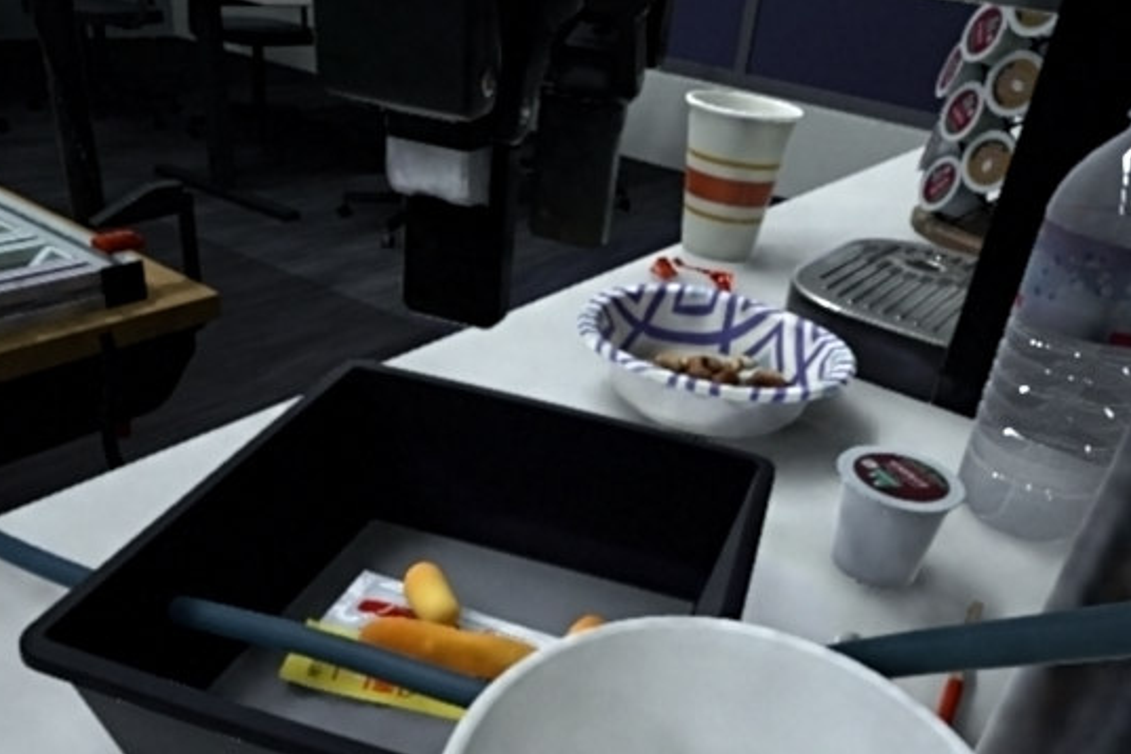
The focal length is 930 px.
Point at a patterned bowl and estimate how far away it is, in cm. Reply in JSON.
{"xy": [729, 319], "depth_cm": 55.7}
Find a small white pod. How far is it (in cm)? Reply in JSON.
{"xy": [883, 483], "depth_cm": 36.5}
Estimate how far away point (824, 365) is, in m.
0.506
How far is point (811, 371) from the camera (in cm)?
51.5
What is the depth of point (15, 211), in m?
0.862
